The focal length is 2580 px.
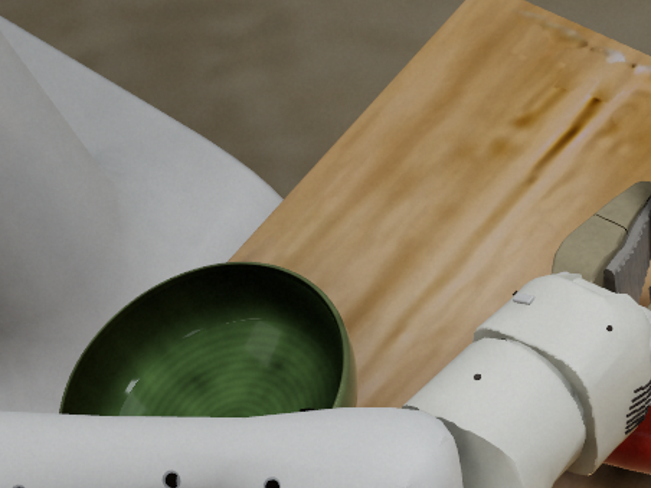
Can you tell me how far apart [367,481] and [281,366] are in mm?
408

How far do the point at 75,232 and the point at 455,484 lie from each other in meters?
0.722

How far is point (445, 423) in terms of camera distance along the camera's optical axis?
1.246 metres

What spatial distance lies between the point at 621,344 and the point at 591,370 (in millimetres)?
25

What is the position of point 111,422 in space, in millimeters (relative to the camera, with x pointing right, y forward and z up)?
(-105, 1269, -88)

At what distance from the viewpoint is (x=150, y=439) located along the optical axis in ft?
4.102

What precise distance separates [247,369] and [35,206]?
0.301 metres

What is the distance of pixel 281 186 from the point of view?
2.370 metres

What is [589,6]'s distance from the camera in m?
2.367

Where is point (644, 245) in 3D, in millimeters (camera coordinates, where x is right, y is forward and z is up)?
(173, 1390, -1)

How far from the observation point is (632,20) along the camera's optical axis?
7.666ft

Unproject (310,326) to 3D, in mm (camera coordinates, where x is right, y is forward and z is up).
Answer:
(-9, 1590, -51)

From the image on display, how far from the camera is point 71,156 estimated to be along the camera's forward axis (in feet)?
6.158

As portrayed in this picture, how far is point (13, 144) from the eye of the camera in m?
1.814

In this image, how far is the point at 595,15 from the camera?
2.357 m

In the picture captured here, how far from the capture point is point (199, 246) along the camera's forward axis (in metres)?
1.974
